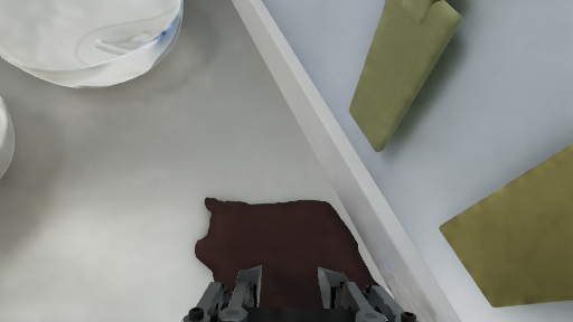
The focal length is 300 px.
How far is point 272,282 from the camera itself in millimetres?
230

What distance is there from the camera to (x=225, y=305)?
0.149m

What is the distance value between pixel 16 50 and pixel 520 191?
0.429m

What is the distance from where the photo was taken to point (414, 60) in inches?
4.92

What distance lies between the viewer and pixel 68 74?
272 mm

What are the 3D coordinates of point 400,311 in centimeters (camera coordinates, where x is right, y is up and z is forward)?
(4.5, -5.9, 11.8)

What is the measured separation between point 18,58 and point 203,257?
0.275 meters

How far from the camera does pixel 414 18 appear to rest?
11.7 centimetres

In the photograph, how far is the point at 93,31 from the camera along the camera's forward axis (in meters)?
0.360

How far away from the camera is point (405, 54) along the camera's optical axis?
12.9cm

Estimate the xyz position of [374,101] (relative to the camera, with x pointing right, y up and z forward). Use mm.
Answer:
(48, 33, 163)

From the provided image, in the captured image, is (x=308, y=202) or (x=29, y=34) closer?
(x=308, y=202)

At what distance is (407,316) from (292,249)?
14.2 centimetres

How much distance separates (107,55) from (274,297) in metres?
0.320

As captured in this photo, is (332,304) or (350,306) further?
(332,304)

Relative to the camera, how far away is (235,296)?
0.126 meters

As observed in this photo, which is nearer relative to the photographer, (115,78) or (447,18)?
(447,18)
